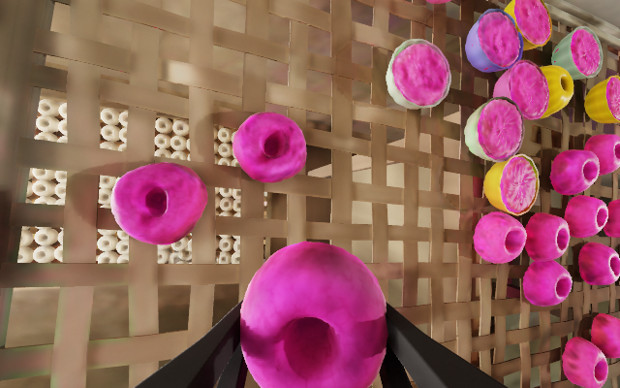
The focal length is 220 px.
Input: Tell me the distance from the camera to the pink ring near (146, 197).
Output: Roughly 6.2 inches from the viewpoint.
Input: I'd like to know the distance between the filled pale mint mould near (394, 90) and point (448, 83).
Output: Somewhere around 2.2 inches.
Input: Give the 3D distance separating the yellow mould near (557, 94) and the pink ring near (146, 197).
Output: They're about 16.9 inches apart.
